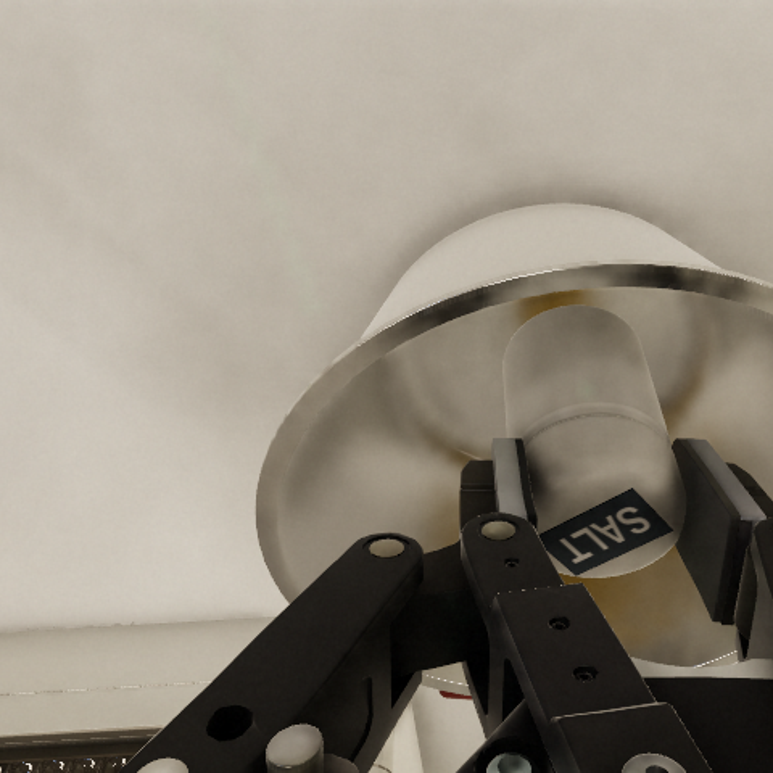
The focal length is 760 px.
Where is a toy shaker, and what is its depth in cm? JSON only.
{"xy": [580, 379], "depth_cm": 16.9}
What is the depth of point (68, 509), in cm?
28.3
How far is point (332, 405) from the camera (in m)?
0.191
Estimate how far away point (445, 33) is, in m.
0.182
